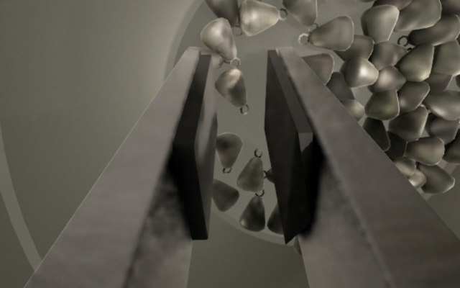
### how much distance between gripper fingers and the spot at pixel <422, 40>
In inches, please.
2.1 inches

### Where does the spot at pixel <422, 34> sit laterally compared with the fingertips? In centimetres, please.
Right by 5.0 centimetres

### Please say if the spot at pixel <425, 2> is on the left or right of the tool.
Right

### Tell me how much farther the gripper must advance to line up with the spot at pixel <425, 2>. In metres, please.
0.005 metres

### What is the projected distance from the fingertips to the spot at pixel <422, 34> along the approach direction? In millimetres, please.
6 millimetres

